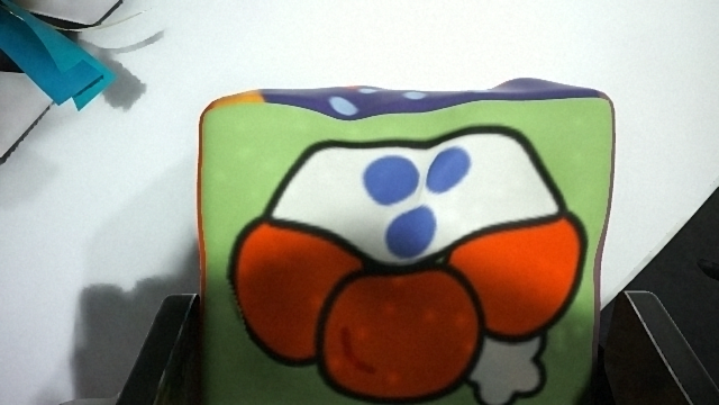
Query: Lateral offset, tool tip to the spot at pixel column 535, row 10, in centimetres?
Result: right by 4 centimetres
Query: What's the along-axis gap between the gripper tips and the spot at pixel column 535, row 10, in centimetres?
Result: 7 centimetres
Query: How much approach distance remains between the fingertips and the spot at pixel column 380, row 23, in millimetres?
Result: 71 millimetres
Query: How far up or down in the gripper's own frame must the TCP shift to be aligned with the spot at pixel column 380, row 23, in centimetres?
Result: up by 5 centimetres
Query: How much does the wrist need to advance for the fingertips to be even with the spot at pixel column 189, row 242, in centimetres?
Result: 5 centimetres
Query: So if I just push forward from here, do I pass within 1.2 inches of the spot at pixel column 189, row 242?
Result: no
